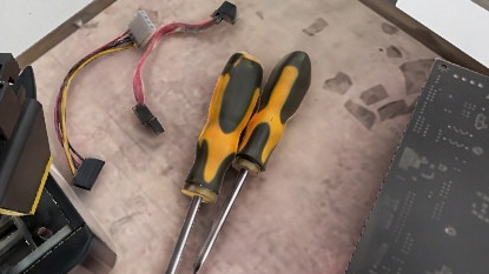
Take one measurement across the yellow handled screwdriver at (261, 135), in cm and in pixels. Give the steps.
Actual span ~ 16.9 cm
Endpoints: (193, 273), (304, 51)
Span in the image = sqrt((304 - 193)**2 + (273 - 51)**2) = 248 px
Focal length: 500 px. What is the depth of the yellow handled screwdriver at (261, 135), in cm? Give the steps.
Distance = focal length * actual span / span in the image = 500 * 16.9 / 248 = 34.1 cm
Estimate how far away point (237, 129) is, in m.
0.342
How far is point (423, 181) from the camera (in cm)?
29.4
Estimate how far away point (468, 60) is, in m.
0.367
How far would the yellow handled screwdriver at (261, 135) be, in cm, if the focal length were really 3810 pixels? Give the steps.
Distance = focal length * actual span / span in the image = 3810 * 16.9 / 248 = 259.6 cm
